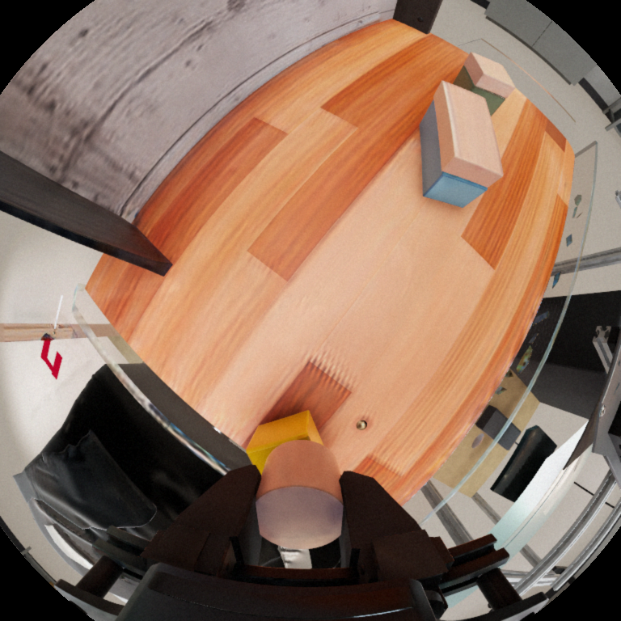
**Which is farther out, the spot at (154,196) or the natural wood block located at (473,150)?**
The spot at (154,196).

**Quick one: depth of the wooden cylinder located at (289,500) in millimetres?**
58 mm.

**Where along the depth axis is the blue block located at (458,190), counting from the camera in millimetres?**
114 mm.

